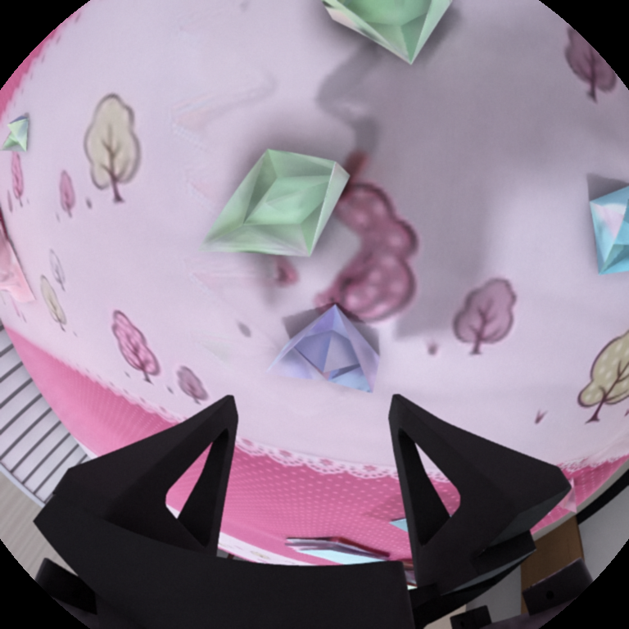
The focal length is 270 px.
Between the lavender paper boat at (350, 362) and point (414, 537), the one closer to the camera is point (414, 537).
The real-world distance between the green paper boat at (267, 219) and point (189, 425) is approximately 8.7 centimeters.
Point (260, 212) has a depth from the camera of 9.9 centimeters.
